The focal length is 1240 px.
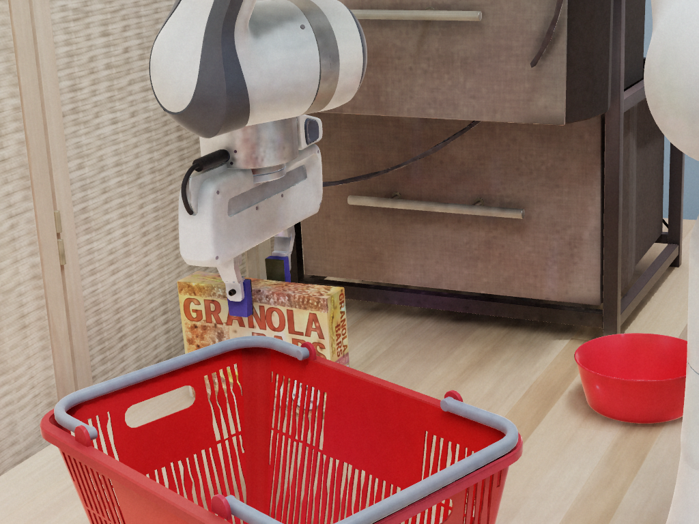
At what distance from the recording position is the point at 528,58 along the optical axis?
110.1cm

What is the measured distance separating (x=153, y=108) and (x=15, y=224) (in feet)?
0.849

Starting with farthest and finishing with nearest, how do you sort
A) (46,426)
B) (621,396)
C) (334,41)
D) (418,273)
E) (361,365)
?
(418,273)
(361,365)
(621,396)
(334,41)
(46,426)

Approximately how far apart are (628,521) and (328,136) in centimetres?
58.5

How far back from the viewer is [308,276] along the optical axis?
4.754 ft

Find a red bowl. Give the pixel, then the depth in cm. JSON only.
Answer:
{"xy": [650, 372], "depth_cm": 116.9}

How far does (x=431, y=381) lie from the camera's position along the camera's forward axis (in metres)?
1.211

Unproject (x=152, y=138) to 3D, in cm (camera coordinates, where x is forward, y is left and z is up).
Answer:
(133.0, 21.2, 13.2)

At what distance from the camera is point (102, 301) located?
1.262 m

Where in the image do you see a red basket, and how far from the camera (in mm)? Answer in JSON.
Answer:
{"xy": [396, 429], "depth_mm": 830}

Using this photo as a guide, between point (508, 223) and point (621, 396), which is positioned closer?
point (621, 396)

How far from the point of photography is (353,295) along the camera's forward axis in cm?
139.2

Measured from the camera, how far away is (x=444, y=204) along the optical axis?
4.196ft

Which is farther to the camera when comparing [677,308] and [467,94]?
[677,308]

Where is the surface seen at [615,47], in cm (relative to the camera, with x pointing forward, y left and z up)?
(117.9, -25.3, 20.4)

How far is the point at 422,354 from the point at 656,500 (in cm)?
37.3

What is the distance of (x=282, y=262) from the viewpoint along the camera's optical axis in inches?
45.93

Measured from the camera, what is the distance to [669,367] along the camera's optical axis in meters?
1.159

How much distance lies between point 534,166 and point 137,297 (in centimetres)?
44.0
